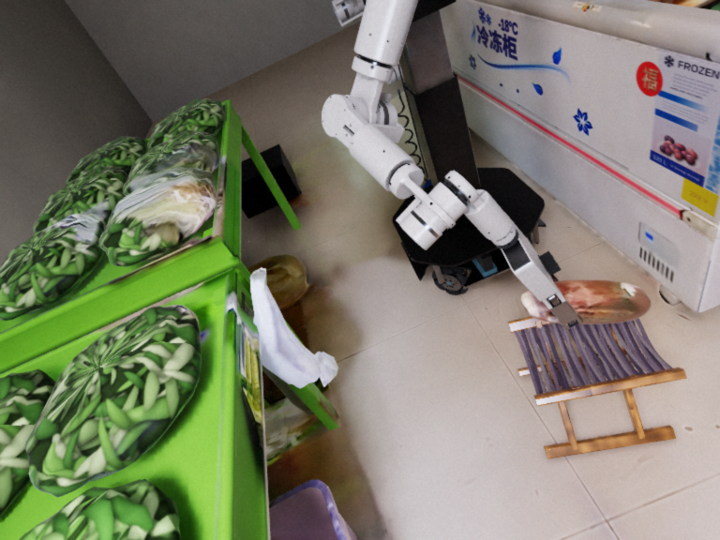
depth of the surface at (61, 476)
A rough figure will do.
The distance from the camera to the surface at (61, 476) comes out to 0.69 m.
How far is the wooden stool at pixel (575, 390) from where the picture was taken? A rough figure will do.
The wooden stool at pixel (575, 390) has a depth from the camera of 0.98 m.
Which one's nearer, the greens at pixel (72, 427) or the surface at (470, 311)?
The greens at pixel (72, 427) and the surface at (470, 311) differ in depth, and the closer of them is the greens at pixel (72, 427).
how far is it the wooden stool at pixel (575, 390) to the greens at pixel (72, 427)
A rough figure will do.
The 3D distance between the wooden stool at pixel (575, 390) and the greens at pixel (72, 427) comes to 1.02 m.
What's the depth to the surface at (360, 102)? A rough figure will do.
The distance between the lens and the surface at (360, 102) is 0.87 m.
Determine whether the surface at (527, 277) or the surface at (512, 472) is closer to the camera.
Between the surface at (512, 472) and the surface at (527, 277), the nearer to the camera turns out to be the surface at (527, 277).
Depth reading at the surface at (376, 397)? A rough figure will do.
Measured from the camera, the surface at (376, 397) is 1.49 m away.
